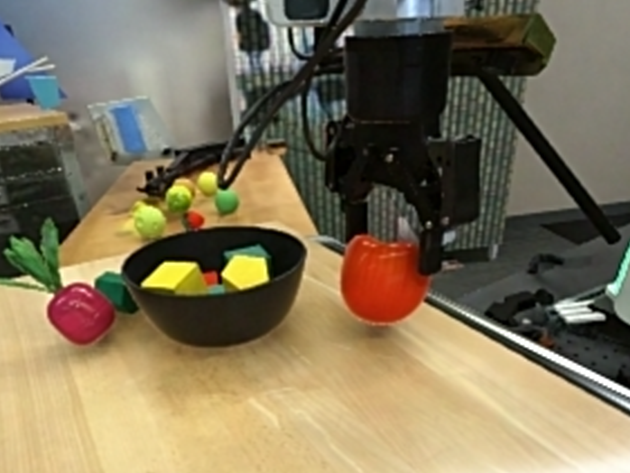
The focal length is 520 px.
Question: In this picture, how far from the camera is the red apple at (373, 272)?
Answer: 41.7 cm

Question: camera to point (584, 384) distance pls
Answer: 42.1 cm

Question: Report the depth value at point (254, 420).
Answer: 35.2 cm

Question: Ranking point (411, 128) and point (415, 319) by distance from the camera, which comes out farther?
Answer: point (415, 319)

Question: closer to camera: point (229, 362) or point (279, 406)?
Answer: point (279, 406)

